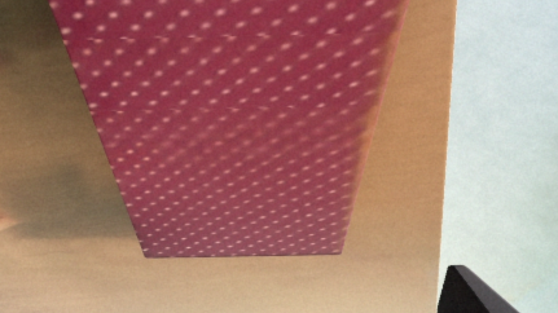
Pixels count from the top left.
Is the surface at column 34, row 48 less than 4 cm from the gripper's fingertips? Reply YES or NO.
NO
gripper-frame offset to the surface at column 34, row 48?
left by 5.0 cm; up by 1.8 cm; forward by 6.3 cm
